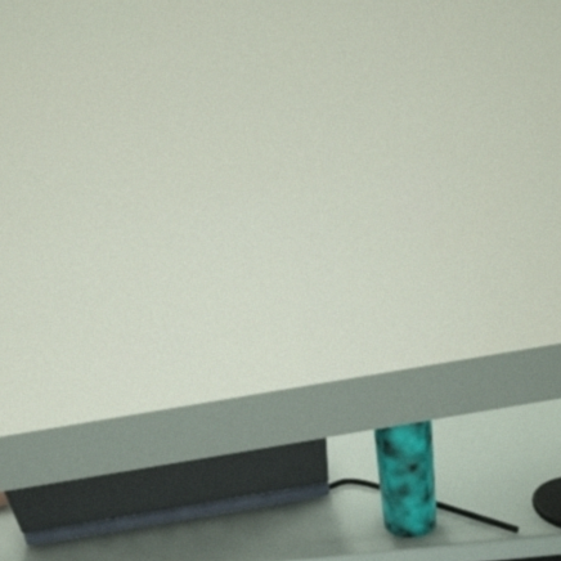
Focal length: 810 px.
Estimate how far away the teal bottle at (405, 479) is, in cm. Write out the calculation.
Physical span ≈ 4.4 cm
Edge pixels: (379, 481), (434, 478)
Span in pixels = sqrt((434 - 379)^2 + (481 - 478)^2) = 55 px
Depth = focal length * physical span / span in pixels = 810 * 4.4 / 55 = 64.8 cm
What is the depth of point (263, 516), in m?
0.729
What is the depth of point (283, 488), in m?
0.732
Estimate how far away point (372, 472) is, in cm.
76.9
